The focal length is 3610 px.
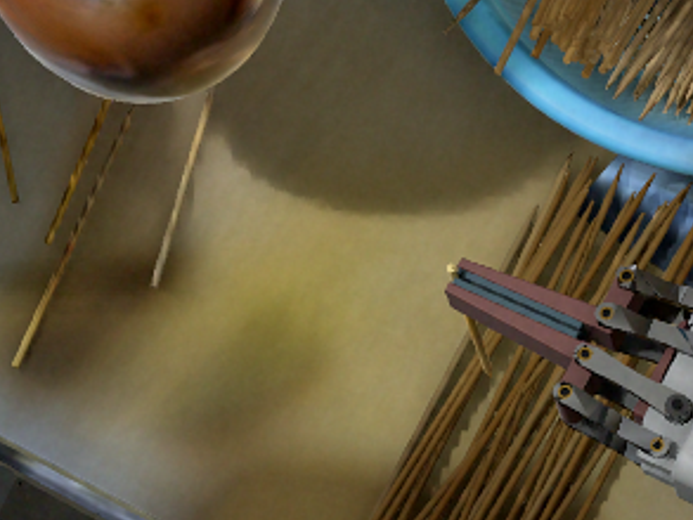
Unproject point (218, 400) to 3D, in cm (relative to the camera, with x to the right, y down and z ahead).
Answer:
(-6.1, 6.7, 172.7)

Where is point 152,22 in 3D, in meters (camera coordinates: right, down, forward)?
(-0.083, -0.101, 1.535)

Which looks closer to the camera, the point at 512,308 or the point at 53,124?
the point at 512,308

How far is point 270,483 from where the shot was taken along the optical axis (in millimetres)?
1711

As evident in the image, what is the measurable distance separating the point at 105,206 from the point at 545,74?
0.234 m

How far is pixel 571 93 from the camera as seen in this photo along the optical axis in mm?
1676

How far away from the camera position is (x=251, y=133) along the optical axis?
1778 mm

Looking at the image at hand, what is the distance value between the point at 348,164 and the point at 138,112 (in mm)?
108

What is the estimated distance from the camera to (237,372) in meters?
1.732

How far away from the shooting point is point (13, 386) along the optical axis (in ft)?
5.677

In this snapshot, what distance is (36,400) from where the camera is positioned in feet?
5.668

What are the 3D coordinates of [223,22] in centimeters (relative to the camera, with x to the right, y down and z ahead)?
(-5.3, -10.2, 155.2)

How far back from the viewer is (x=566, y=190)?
1765 millimetres

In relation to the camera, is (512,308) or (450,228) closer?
(512,308)

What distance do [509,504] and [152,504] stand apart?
0.554ft

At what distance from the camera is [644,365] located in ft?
5.681

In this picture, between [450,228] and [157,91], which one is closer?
[157,91]

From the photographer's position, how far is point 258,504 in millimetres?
1707

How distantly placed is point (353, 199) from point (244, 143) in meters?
0.062

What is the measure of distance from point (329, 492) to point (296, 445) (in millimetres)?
28

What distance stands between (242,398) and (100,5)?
0.876ft
